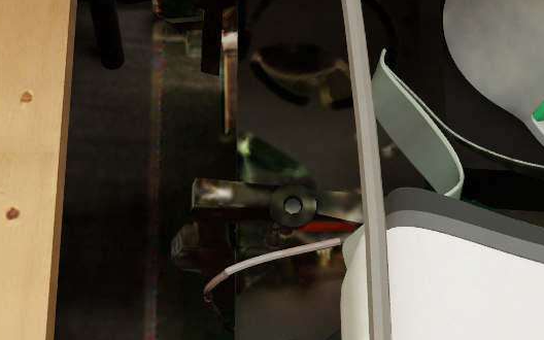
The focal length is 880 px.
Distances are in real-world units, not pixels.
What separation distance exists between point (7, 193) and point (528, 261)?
1.072ft

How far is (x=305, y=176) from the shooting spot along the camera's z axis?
604 mm

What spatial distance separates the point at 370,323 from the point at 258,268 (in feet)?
1.302

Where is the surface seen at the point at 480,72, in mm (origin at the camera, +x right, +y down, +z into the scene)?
(133, -62, 561)

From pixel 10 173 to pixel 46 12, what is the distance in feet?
0.394

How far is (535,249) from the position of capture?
1.178 ft

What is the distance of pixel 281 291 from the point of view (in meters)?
0.570

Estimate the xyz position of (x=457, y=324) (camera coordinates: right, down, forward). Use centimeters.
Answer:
(7.0, 5.8, 33.2)

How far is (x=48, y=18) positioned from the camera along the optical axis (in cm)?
59.5

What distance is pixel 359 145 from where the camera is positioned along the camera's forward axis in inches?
7.84

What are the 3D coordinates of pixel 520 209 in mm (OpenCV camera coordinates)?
(171, 27, 604)

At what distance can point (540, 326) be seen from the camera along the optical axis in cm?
32.8

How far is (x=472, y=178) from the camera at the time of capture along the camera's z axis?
1.838 ft

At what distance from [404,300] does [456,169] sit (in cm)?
13.9

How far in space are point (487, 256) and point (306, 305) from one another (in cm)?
22.8

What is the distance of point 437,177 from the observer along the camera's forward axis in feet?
1.576

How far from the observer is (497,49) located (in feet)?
1.778

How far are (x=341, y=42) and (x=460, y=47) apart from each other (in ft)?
0.353
